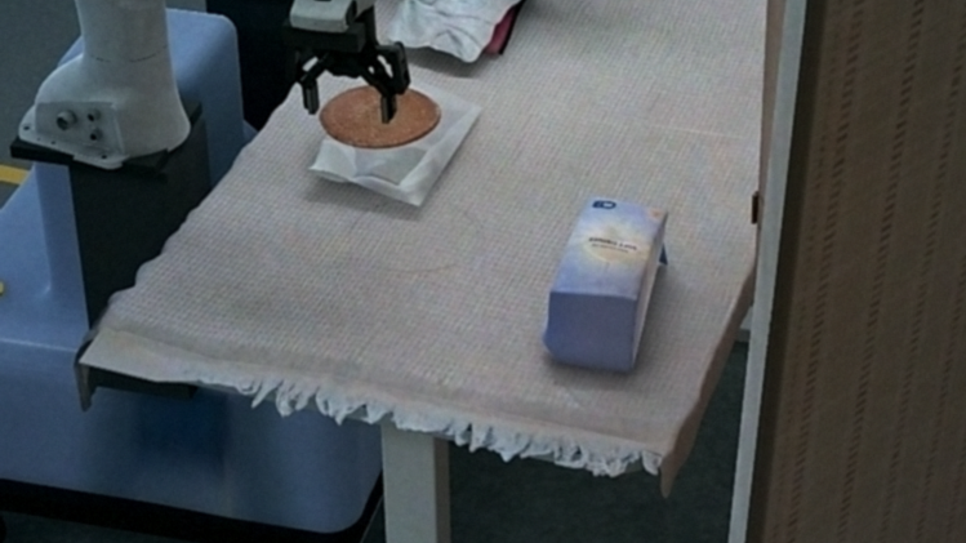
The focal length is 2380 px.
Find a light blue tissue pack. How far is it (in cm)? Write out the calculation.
Location: (606, 332)
Edges: (558, 267), (649, 298)
Apparent span = √((649 − 558)² + (298 − 267)²) = 96 px
Physical span ≈ 11.8 cm
Depth = focal length × physical span / apparent span = 2380 × 11.8 / 96 = 292.5 cm
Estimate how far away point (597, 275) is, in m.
2.781
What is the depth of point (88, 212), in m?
3.201
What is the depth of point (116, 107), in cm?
309.3
